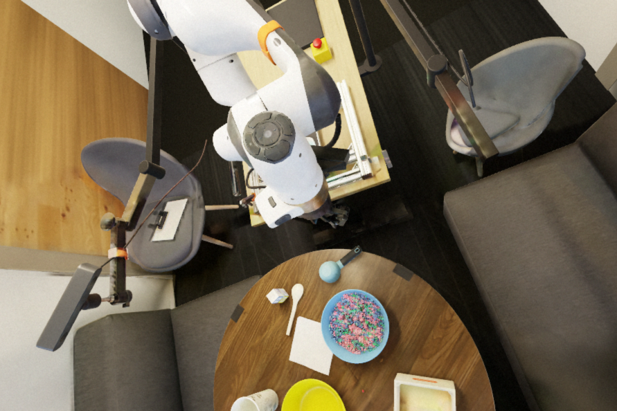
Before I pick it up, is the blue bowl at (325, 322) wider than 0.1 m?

Yes.

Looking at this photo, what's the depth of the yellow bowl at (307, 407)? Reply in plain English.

Maybe 0.785 m.

